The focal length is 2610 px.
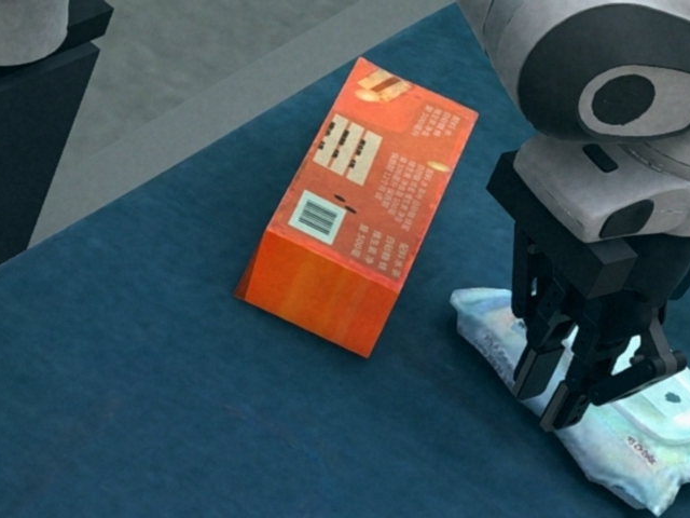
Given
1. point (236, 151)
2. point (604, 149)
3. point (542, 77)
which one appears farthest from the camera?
point (236, 151)

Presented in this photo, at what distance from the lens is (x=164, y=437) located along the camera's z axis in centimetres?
143.7

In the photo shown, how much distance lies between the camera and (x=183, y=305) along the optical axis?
1532 millimetres

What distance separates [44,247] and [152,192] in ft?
0.341

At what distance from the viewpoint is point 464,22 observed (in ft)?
6.247

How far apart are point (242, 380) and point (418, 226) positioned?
0.530 feet

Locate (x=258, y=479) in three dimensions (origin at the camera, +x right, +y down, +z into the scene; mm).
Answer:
(-48, 122, 1438)

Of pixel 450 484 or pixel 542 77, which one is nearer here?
pixel 542 77

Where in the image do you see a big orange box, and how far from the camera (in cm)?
[398,132], 165.6 cm

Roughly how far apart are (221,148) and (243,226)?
0.077m

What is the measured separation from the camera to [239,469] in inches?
56.63

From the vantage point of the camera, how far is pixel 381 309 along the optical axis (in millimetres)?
1533

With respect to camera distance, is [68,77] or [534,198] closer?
[534,198]

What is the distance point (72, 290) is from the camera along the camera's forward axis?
1506mm

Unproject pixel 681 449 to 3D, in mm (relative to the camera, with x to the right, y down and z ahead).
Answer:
(200, 113, 1549)

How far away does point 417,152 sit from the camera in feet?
5.400

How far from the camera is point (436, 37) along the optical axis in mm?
1873

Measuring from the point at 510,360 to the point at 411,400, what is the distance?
0.074 metres
